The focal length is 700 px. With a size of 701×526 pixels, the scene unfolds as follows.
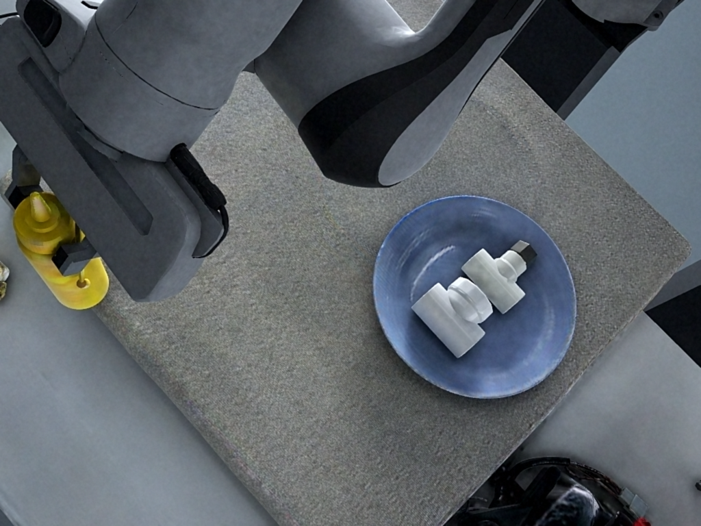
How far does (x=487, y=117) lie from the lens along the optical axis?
0.769 m

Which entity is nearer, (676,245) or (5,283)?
(5,283)

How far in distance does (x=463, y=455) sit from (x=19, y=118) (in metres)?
0.456

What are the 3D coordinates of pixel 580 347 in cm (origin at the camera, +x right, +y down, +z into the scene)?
(22.8, 8.4, 69.6)

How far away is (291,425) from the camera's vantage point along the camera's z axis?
62.5 centimetres

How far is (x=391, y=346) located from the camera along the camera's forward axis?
63.9 cm

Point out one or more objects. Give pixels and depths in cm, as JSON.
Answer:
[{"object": "white tee pipe", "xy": [463, 300], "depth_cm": 64.3}, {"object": "black car component", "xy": [558, 501], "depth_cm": 63.7}]

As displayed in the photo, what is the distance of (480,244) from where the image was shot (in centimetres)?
71.0

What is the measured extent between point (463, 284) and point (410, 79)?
11.45 inches

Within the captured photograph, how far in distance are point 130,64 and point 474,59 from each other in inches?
7.59

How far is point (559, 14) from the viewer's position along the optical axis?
101.4cm

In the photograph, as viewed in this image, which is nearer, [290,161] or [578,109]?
[290,161]

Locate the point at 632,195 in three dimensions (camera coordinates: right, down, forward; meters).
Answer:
(0.308, -0.074, 0.766)

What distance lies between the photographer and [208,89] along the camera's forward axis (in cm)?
39.8

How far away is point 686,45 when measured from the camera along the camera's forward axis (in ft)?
6.171

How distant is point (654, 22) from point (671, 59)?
0.995m

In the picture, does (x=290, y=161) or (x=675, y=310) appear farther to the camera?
(x=675, y=310)

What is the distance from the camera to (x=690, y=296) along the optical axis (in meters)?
1.171
